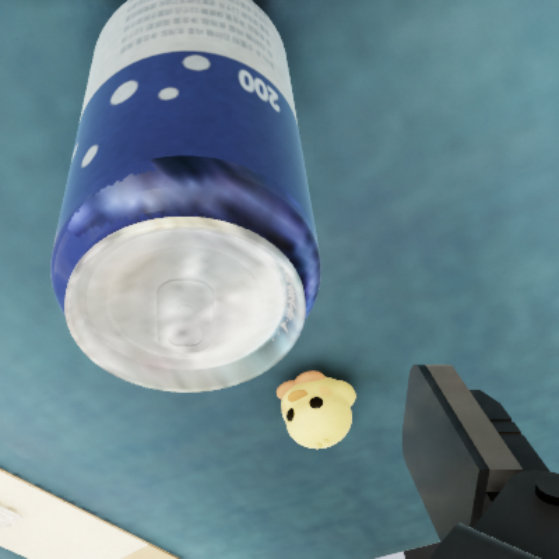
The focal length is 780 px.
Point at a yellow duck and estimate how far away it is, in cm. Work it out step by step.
Position in the image: (326, 405)
Opposite edges: (306, 371), (333, 444)
Apparent span = sqrt((333 - 306)**2 + (444 - 371)**2) = 78 px
Physical span ~ 3.5 cm
Distance from the camera = focal length * physical span / apparent span = 780 * 3.5 / 78 = 35.0 cm
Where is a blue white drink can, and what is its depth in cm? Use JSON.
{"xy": [143, 208], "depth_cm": 16.2}
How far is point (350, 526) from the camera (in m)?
0.469
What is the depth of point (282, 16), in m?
0.251
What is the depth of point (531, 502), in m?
0.108
